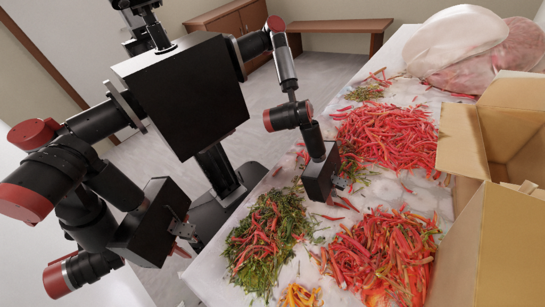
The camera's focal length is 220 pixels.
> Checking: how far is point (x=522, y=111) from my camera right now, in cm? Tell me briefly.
That's 53.9 cm.
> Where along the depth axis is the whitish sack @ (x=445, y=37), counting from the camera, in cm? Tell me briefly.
Approximately 95.3 cm.
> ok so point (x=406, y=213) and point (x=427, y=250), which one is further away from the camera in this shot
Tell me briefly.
Point (x=406, y=213) lies farther out.
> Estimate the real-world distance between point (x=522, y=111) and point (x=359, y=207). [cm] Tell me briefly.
They're about 45.1 cm apart.
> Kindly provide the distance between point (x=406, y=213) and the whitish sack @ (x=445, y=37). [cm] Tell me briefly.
roughly 84.5 cm
